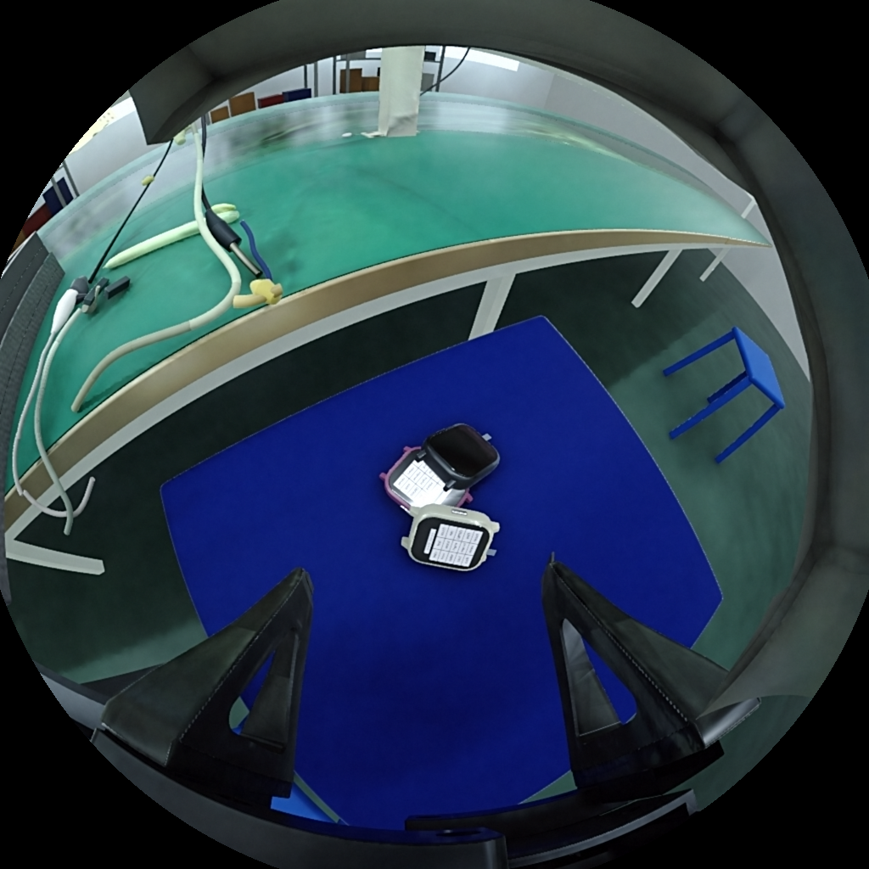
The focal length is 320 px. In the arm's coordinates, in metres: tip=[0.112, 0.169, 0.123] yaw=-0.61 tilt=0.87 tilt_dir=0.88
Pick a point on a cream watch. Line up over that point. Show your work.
Cream watch: pixel (446, 546)
Spot straight below the gripper: (411, 574)
Error right in the picture ≈ 0.020 m
Error up in the picture ≈ 0.017 m
Picture right, in the arm's axes = (cos(yaw), sin(yaw)) = (cos(-0.61), sin(-0.61)) = (0.820, -0.573)
Picture up, in the arm's axes = (-sin(yaw), cos(yaw)) = (0.573, 0.820)
Move = error right × picture right + error up × picture up = 0.020 × (0.820, -0.573) + 0.017 × (0.573, 0.820) = (0.026, 0.002) m
Goal = tip + move = (0.112, 0.169) + (0.026, 0.002) = (0.138, 0.171) m
Length of the move = √(0.026² + 0.002²) = 0.026 m
Lined up before moving (within 0.02 m)? 0.026 ≥ 0.02, so no
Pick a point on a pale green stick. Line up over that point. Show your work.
Pale green stick: pixel (184, 233)
Spot straight below the gripper: (411, 574)
Error right in the picture ≈ -0.197 m
Error up in the picture ≈ 0.220 m
Picture right, in the arm's axes = (cos(yaw), sin(yaw)) = (cos(-0.61), sin(-0.61)) = (0.820, -0.573)
Picture up, in the arm's axes = (-sin(yaw), cos(yaw)) = (0.573, 0.820)
Move = error right × picture right + error up × picture up = -0.197 × (0.820, -0.573) + 0.220 × (0.573, 0.820) = (-0.035, 0.293) m
Goal = tip + move = (0.112, 0.169) + (-0.035, 0.293) = (0.077, 0.462) m
Length of the move = √((-0.035)² + 0.293²) = 0.295 m
Lined up before moving (within 0.02 m)? 0.295 ≥ 0.02, so no
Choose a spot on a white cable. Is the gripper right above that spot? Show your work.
White cable: pixel (84, 389)
Spot straight below the gripper: (411, 574)
Error right in the picture ≈ -0.190 m
Error up in the picture ≈ 0.068 m
Picture right, in the arm's axes = (cos(yaw), sin(yaw)) = (cos(-0.61), sin(-0.61)) = (0.820, -0.573)
Picture up, in the arm's axes = (-sin(yaw), cos(yaw)) = (0.573, 0.820)
Move = error right × picture right + error up × picture up = -0.190 × (0.820, -0.573) + 0.068 × (0.573, 0.820) = (-0.117, 0.165) m
Goal = tip + move = (0.112, 0.169) + (-0.117, 0.165) = (-0.005, 0.334) m
Length of the move = √((-0.117)² + 0.165²) = 0.202 m
Lined up (within 0.02 m)? 0.202 ≥ 0.02, so no
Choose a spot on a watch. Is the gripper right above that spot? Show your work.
Watch: pixel (451, 448)
Spot straight below the gripper: (411, 574)
Error right in the picture ≈ 0.022 m
Error up in the picture ≈ 0.077 m
Picture right, in the arm's axes = (cos(yaw), sin(yaw)) = (cos(-0.61), sin(-0.61)) = (0.820, -0.573)
Picture up, in the arm's axes = (-sin(yaw), cos(yaw)) = (0.573, 0.820)
Move = error right × picture right + error up × picture up = 0.022 × (0.820, -0.573) + 0.077 × (0.573, 0.820) = (0.062, 0.051) m
Goal = tip + move = (0.112, 0.169) + (0.062, 0.051) = (0.174, 0.220) m
Length of the move = √(0.062² + 0.051²) = 0.080 m
Lined up (within 0.02 m)? 0.080 ≥ 0.02, so no
